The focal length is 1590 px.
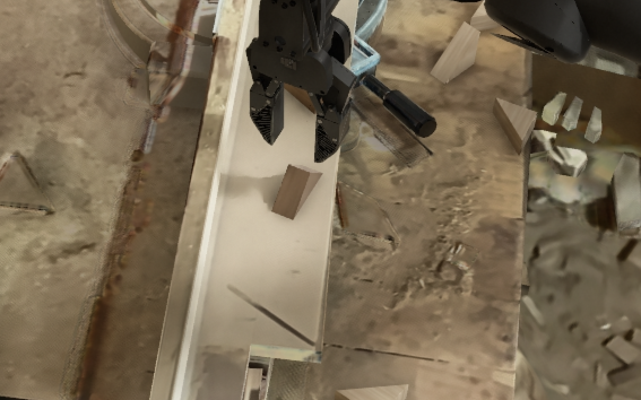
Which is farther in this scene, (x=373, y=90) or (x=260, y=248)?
(x=373, y=90)

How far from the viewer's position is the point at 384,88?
5.723 ft

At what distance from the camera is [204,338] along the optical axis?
1467 millimetres

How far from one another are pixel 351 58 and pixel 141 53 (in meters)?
0.246

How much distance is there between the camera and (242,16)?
1661 mm

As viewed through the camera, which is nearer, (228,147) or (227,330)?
(227,330)

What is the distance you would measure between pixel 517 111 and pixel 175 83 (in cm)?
37.8

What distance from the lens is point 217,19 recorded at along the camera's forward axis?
1.650 meters

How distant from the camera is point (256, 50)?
55.83 inches

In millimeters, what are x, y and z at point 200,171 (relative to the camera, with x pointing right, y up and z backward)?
(-114, 27, -1515)

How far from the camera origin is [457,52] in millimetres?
1819

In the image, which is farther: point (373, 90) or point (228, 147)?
point (373, 90)

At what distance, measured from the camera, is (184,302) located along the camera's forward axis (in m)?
1.410

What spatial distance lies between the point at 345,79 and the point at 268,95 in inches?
3.47

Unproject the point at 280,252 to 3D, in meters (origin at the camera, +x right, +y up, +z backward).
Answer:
(-0.038, -0.051, -1.540)

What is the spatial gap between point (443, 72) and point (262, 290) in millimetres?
438

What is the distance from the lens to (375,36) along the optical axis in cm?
184.4
